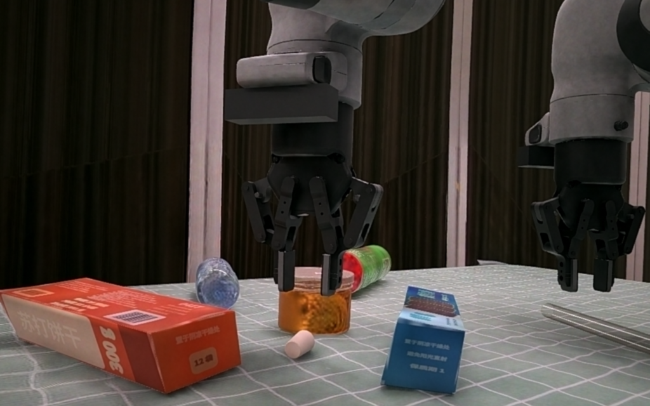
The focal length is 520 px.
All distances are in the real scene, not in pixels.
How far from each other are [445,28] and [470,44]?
0.081m

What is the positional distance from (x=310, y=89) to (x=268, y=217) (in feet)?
0.504

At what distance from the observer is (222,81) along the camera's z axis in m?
1.049

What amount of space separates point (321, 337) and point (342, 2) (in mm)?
313

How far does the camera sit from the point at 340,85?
1.434 feet

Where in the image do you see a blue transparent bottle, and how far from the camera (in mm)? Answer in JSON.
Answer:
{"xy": [209, 278], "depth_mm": 616}

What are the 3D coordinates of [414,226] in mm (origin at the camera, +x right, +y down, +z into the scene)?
(246, 63, 1417)

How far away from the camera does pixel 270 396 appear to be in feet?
1.207

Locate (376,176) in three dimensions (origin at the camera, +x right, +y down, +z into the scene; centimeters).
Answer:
(14.5, -7.4, 145.2)

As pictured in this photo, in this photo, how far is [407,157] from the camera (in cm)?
143.1

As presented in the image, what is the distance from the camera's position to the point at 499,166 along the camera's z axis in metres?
1.423

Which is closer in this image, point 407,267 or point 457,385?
point 457,385

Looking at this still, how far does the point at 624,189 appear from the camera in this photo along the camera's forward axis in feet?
4.773

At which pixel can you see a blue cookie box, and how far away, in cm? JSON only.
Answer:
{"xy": [412, 345], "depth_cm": 38.7}

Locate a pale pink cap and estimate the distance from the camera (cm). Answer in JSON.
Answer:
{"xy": [299, 346], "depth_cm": 44.9}

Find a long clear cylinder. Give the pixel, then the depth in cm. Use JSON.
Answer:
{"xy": [607, 328], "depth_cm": 56.1}

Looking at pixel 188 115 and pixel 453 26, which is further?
pixel 453 26

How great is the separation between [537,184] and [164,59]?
1.022 meters

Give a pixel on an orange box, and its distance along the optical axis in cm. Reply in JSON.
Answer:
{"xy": [119, 324], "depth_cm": 37.9}

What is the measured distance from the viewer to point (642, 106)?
1.442 metres

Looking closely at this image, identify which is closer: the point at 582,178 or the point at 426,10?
the point at 426,10

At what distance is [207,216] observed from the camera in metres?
1.033
